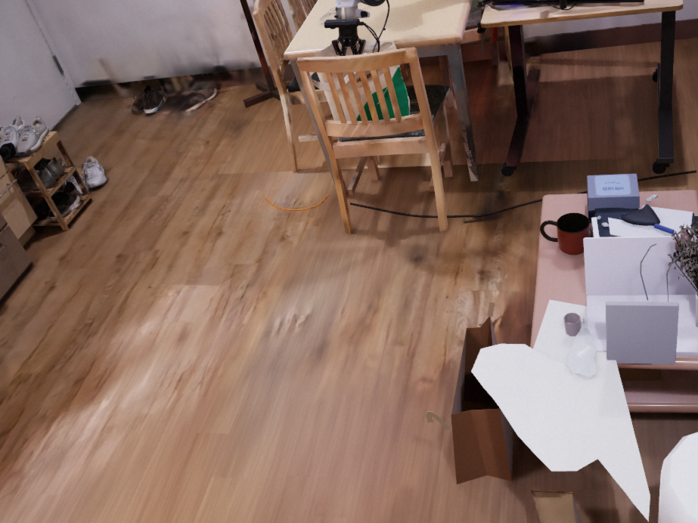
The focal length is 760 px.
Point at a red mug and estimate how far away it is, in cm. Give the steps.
Pixel: (569, 224)
Endpoints: (542, 234), (589, 234)
Apparent size = 589 - 542 = 47 px
Real size ≈ 15.1 cm
Distance = focal length · real size / apparent size = 760 · 15.1 / 47 = 244.2 cm
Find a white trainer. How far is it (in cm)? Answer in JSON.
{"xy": [32, 137], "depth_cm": 370.0}
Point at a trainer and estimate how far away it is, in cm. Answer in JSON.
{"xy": [93, 177], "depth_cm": 418.5}
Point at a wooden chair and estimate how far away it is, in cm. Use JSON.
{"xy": [275, 45], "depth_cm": 362.8}
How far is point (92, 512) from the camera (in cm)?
249.7
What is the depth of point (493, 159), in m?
3.652
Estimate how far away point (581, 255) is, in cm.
234.0
